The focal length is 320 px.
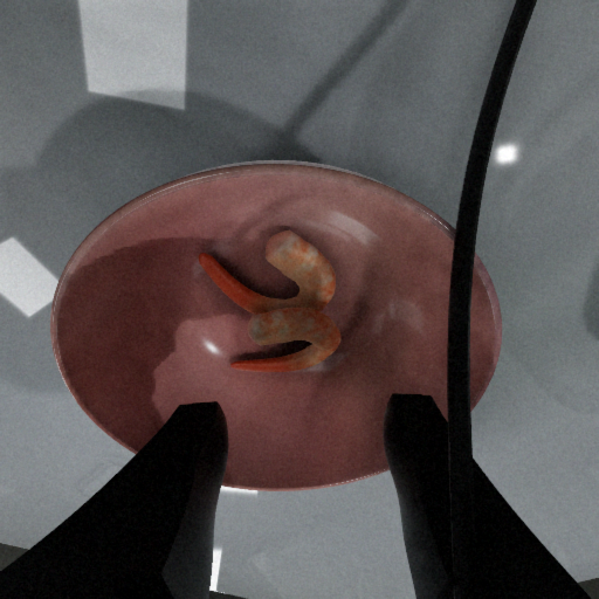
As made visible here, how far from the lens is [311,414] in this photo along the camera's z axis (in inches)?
6.05

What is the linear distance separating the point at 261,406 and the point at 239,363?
0.025m

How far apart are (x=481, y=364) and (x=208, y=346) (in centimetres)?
10.9

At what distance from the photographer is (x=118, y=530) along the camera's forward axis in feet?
0.200

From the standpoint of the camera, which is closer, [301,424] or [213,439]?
[213,439]

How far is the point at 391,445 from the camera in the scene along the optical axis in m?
0.093

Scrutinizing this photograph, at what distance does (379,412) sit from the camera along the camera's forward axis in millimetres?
140

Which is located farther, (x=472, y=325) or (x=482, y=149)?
(x=472, y=325)

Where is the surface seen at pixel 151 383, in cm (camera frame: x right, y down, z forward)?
(-6.0, 3.4, 12.9)

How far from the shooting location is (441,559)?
6.2 cm

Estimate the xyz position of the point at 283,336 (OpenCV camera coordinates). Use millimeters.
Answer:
(-6, 15, 128)

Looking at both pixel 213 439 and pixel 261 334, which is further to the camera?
pixel 261 334

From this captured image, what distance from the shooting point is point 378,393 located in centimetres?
14.3

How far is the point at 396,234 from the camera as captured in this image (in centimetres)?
10.7

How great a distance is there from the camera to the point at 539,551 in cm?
6.4

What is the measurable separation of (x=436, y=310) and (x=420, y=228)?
0.127ft

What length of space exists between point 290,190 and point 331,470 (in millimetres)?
116
